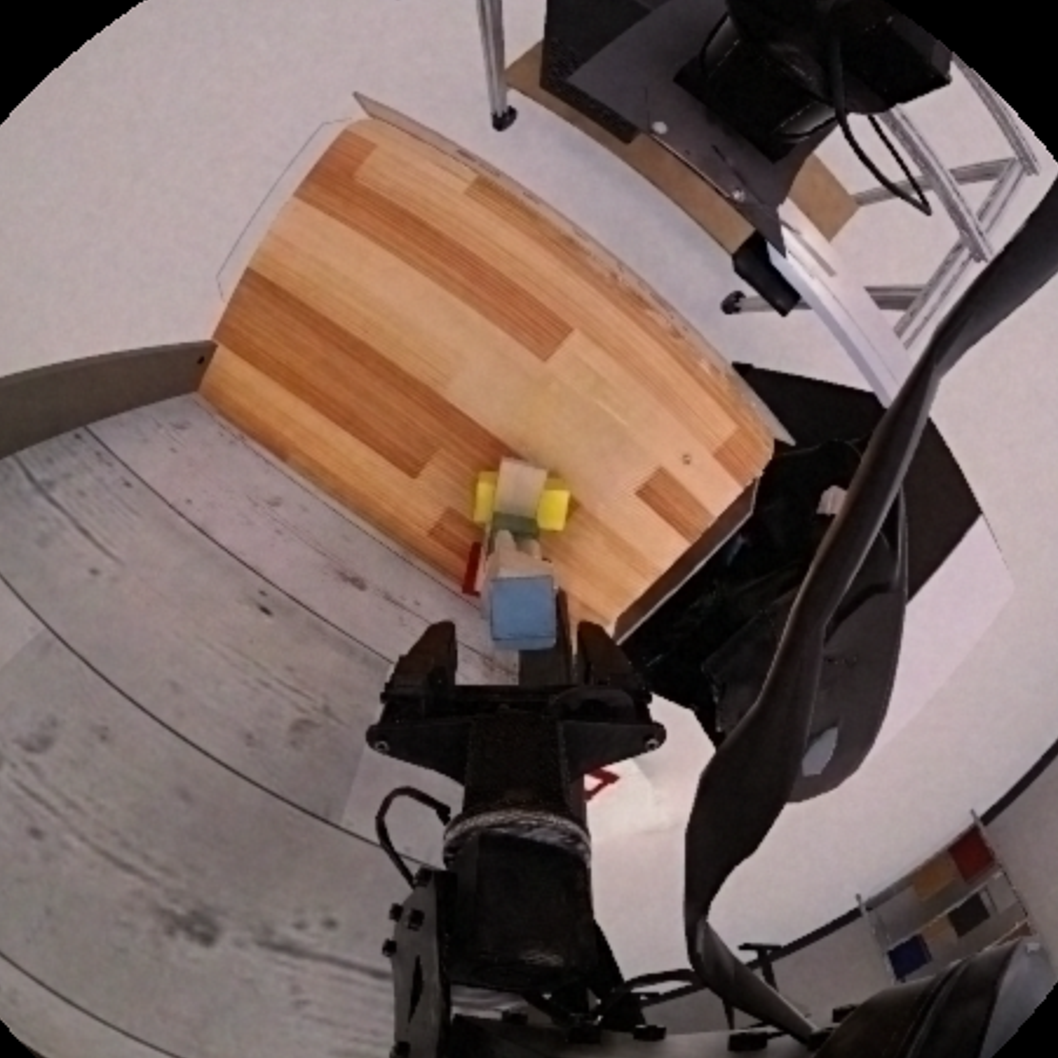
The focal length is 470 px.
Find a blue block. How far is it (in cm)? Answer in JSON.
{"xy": [526, 604], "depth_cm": 21.0}
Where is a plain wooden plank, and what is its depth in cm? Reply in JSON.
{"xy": [514, 498], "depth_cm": 28.3}
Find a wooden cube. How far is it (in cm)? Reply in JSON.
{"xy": [521, 568], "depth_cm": 22.1}
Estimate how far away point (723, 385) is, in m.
0.29
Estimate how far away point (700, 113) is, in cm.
17.9
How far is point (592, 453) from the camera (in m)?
0.31
